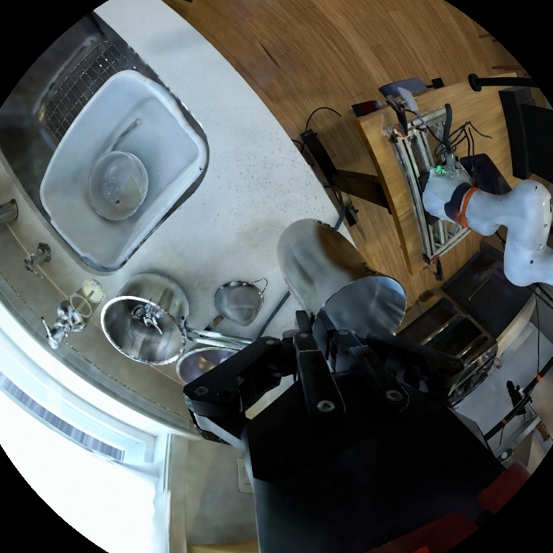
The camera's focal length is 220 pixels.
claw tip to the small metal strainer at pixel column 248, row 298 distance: 27.8 centimetres
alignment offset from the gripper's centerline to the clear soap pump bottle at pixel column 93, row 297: 40.0 centimetres left / 5.4 centimetres down
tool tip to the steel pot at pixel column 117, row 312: 42.7 centimetres
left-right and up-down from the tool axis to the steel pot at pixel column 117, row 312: 35.4 centimetres left / 9.4 centimetres down
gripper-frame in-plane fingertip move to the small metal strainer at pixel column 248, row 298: 7.0 centimetres left / 7.3 centimetres down
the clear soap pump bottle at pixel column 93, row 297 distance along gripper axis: 19.8 centimetres
